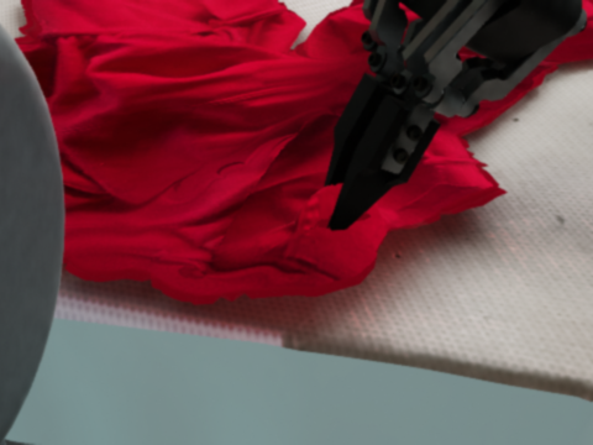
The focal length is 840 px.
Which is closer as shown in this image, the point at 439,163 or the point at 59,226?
the point at 59,226

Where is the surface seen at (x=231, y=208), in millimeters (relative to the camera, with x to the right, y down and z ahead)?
(-30, -7, 389)

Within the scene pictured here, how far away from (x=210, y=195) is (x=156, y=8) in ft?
0.835

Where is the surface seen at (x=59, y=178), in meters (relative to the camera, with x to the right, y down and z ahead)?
(-0.072, -0.013, 0.254)

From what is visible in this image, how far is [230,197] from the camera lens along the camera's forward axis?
1.296ft

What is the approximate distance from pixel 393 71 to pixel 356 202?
5.3 centimetres

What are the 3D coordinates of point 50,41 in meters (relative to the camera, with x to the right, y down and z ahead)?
(-0.164, -0.120, 0.551)

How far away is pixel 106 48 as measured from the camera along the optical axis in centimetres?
53.7

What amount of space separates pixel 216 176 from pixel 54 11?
258 millimetres

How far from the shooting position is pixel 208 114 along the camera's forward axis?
0.463 metres

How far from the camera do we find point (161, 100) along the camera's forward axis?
1.566 ft

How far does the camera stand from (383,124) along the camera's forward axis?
12.29 inches

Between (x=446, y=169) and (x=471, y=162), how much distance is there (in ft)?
0.054

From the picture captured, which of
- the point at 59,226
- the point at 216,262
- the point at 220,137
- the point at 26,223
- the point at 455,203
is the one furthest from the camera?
the point at 220,137

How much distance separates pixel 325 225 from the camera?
1.112ft

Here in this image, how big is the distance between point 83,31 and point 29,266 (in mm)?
356

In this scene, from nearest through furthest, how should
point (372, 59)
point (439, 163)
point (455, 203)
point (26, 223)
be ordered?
1. point (26, 223)
2. point (372, 59)
3. point (455, 203)
4. point (439, 163)

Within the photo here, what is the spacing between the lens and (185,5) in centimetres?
60.6

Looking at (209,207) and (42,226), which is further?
(209,207)

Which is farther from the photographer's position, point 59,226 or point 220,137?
point 220,137

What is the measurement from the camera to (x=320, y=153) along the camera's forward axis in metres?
0.425

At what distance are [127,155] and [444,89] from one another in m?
0.201

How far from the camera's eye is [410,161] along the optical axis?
320 mm
